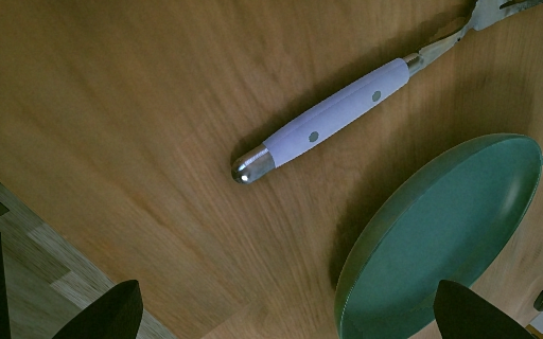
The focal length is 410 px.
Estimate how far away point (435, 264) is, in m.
0.34
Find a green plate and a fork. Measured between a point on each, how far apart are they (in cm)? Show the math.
Green plate: at (492, 196), depth ≈ 32.0 cm
Fork: at (302, 139), depth ≈ 16.9 cm
Gap across the image ≈ 16.5 cm
Depth gap = 32.0 − 16.9 = 15.1 cm
Total distance = √(gap across the image² + depth gap²) = √(16.5² + 15.1²) = 22.4 cm
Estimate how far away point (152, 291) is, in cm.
18.5
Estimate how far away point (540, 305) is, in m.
0.70
